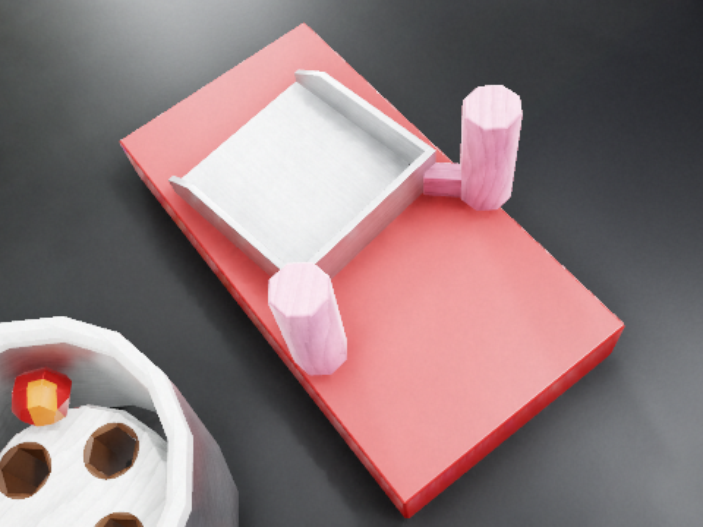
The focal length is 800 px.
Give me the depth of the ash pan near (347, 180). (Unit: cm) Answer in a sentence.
From where the picture was taken, the ash pan near (347, 180) is about 25.4 cm away.
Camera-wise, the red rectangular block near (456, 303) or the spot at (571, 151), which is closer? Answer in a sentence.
For the red rectangular block near (456, 303) versus the spot at (571, 151), closer to the camera is the red rectangular block near (456, 303).
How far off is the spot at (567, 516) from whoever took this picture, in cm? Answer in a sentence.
The camera sees the spot at (567, 516) at a depth of 22.6 cm.
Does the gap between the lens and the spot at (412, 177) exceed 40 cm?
No
